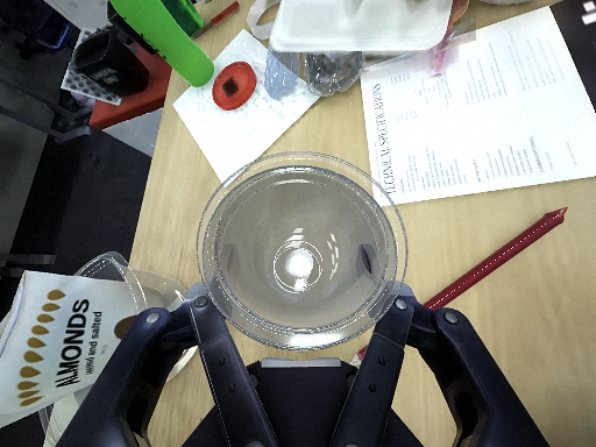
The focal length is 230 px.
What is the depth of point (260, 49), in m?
0.44
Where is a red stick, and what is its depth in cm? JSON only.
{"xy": [456, 290], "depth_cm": 22.2}
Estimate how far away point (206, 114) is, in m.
0.45
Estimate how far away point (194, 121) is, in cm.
45.8
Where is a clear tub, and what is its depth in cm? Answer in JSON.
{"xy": [289, 239], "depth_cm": 16.1}
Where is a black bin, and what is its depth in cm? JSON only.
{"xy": [113, 58], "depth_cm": 79.9}
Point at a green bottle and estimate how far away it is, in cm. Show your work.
Pixel: (165, 36)
Edges: (153, 47), (176, 23)
Apparent size = √((176 − 153)² + (47 − 23)²) = 33 px
Real size ≈ 5.6 cm
Distance = focal length × real size / apparent size = 230 × 5.6 / 33 = 39.0 cm
